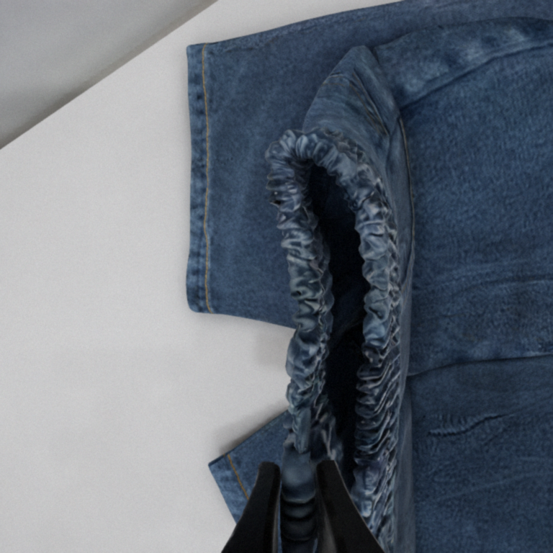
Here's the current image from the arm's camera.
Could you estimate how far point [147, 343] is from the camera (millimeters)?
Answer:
Roughly 332 millimeters
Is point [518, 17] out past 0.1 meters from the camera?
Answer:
Yes
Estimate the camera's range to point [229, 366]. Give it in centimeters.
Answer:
Roughly 31.8 centimeters
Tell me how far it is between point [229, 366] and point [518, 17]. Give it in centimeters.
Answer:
Roughly 26.6 centimeters
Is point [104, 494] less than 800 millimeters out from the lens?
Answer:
Yes
